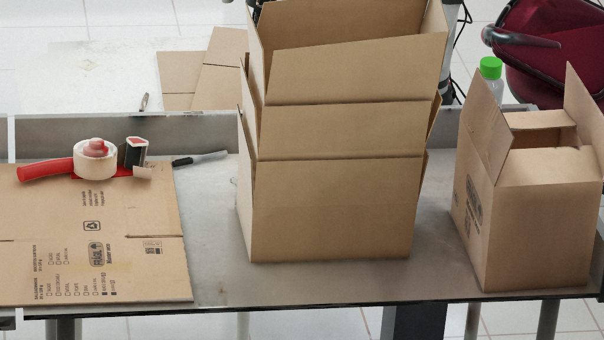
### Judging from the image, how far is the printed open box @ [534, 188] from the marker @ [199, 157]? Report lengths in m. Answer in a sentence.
In the real scene, the printed open box @ [534, 188] and the marker @ [199, 157] are separated by 0.84 metres, point to point.

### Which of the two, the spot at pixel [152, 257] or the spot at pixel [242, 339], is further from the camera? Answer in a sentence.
For the spot at pixel [152, 257] versus the spot at pixel [242, 339], the deeper object is the spot at pixel [242, 339].

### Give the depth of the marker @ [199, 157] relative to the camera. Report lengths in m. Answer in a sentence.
The image puts the marker @ [199, 157] at a depth of 4.05 metres.

